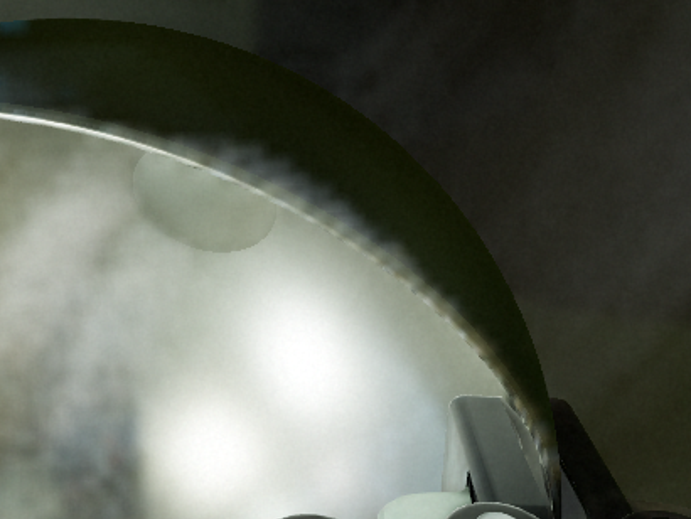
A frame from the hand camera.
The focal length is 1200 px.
The distance between the lens and the spot at x=132, y=169 is 19.4 cm.
From the look of it, the spot at x=160, y=310 is 21.1 cm from the camera.
Relative to the camera, the spot at x=609, y=334 is deeper than the spot at x=76, y=115 by 14.4 cm.
In this image, the depth of the spot at x=191, y=373 is roughly 21.3 cm.
With the spot at x=100, y=22 set to zero depth, the spot at x=299, y=258 sits at 6.2 cm.
